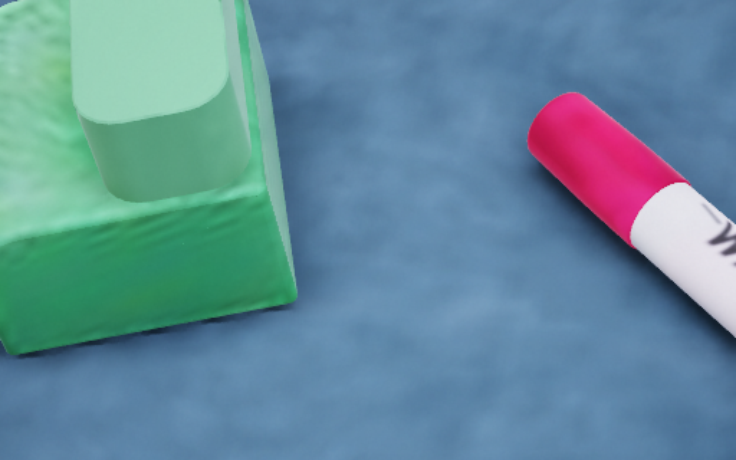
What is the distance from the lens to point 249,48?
0.354 metres

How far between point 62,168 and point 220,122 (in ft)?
0.124

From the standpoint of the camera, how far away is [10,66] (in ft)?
1.173

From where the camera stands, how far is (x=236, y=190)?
32.9 cm

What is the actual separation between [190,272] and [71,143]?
0.034 metres

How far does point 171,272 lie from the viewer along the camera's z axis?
343 mm

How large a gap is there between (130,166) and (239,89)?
1.02 inches

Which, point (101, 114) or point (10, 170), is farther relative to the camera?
point (10, 170)

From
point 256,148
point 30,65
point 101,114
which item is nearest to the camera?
point 101,114

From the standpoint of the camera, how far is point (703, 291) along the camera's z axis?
0.332m

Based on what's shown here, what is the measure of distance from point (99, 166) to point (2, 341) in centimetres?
5.0

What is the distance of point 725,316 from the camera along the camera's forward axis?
330mm

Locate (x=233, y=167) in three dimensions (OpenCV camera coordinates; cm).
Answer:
(-2.5, -1.2, 32.8)

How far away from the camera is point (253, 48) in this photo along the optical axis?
366 millimetres

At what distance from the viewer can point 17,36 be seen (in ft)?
1.190

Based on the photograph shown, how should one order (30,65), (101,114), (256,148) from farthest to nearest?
(30,65), (256,148), (101,114)

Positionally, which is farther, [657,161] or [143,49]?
[657,161]

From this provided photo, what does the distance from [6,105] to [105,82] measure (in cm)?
4.0

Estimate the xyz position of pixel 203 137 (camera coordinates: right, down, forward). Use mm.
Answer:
(-30, -17, 319)

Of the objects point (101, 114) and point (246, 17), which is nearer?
point (101, 114)

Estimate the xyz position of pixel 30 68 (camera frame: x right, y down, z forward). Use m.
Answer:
(-0.068, -0.032, 0.356)

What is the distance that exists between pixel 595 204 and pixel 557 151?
14 mm

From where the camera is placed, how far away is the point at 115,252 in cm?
33.7
